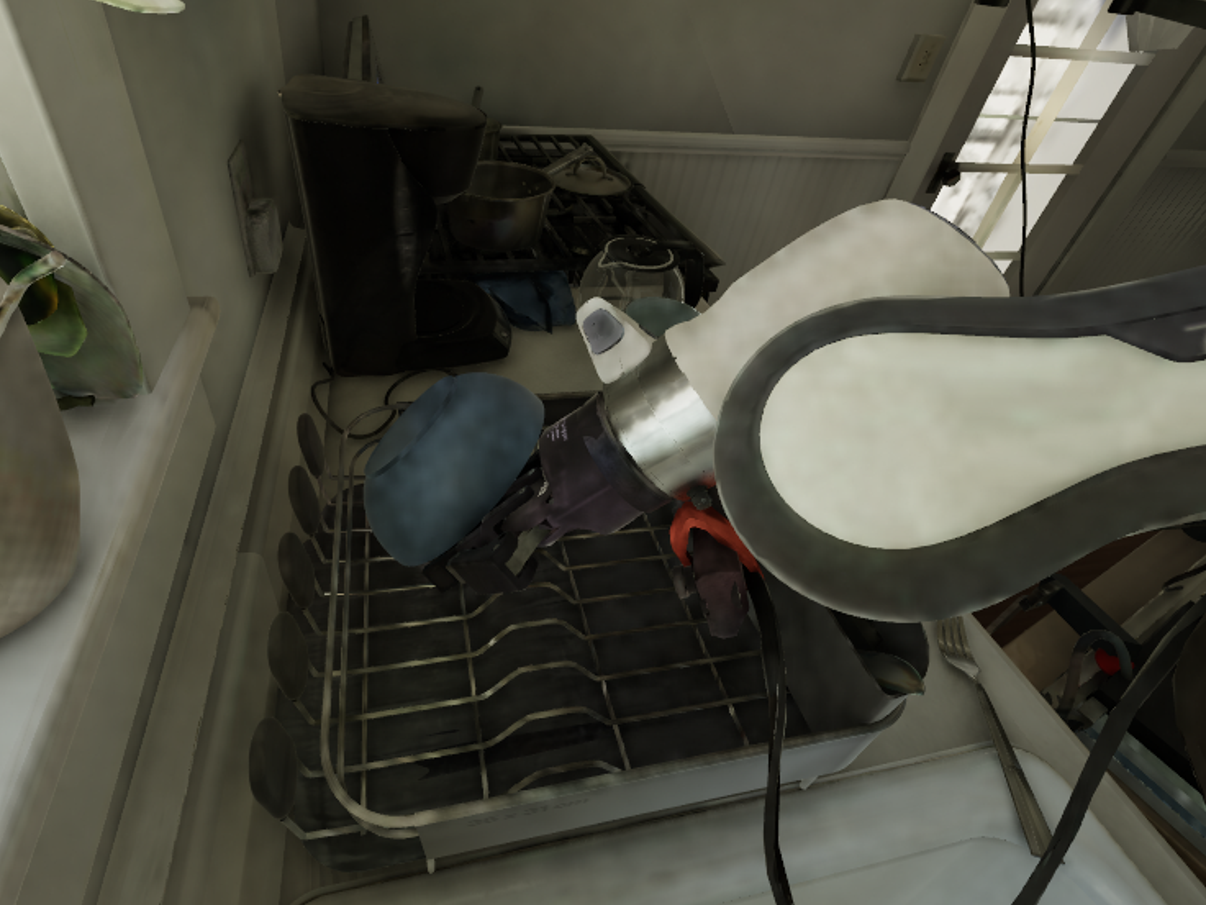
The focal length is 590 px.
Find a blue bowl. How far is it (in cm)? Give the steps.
Location: (479, 445)
Opposite edges: (378, 539), (516, 382)
Apparent span = √((516 - 378)² + (539 - 382)²) = 209 px
Actual span ≈ 15.2 cm
Distance from the camera = focal length · actual span / apparent span = 590 · 15.2 / 209 = 42.9 cm
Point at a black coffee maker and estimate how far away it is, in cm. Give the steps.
Location: (410, 156)
Opposite edges: (380, 83), (414, 370)
Apparent span = √((414 - 380)² + (370 - 83)²) = 289 px
Actual span ≈ 32.8 cm
Distance from the camera = focal length · actual span / apparent span = 590 · 32.8 / 289 = 67.0 cm
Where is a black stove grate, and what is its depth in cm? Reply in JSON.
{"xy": [541, 263], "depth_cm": 95.9}
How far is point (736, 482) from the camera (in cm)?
19.6
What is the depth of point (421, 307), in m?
0.811
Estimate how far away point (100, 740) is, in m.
0.243
